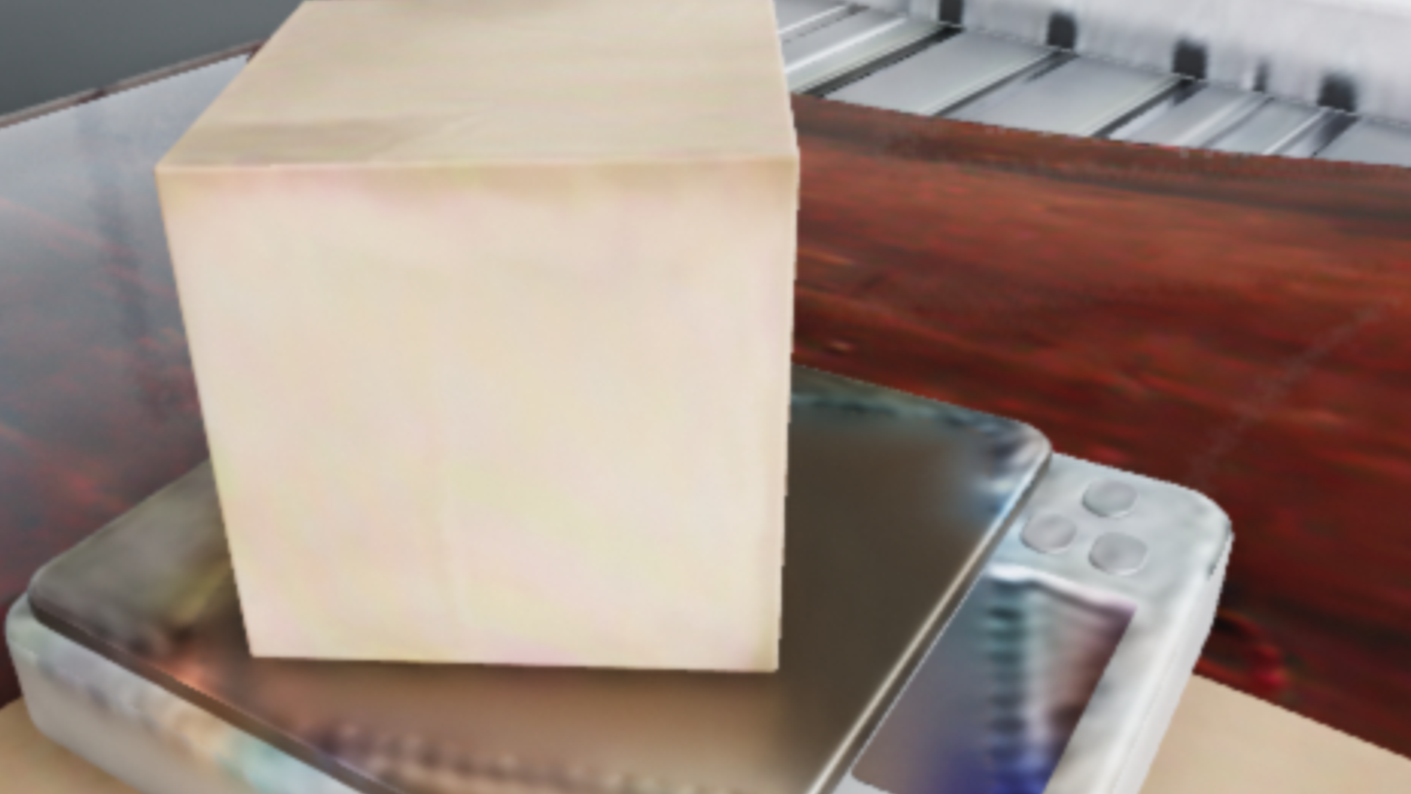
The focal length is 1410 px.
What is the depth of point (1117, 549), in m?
0.173
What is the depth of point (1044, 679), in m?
0.155
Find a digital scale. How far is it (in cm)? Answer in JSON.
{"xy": [992, 619], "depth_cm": 16.4}
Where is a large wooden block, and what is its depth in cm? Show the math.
Pixel: (506, 345)
Edges: (186, 328), (789, 328)
Span in the image = 789 - 186 = 603 px
True span ~ 5.9 cm
Depth = focal length * true span / span in the image = 1410 * 5.9 / 603 = 13.8 cm
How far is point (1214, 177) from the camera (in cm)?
31.3
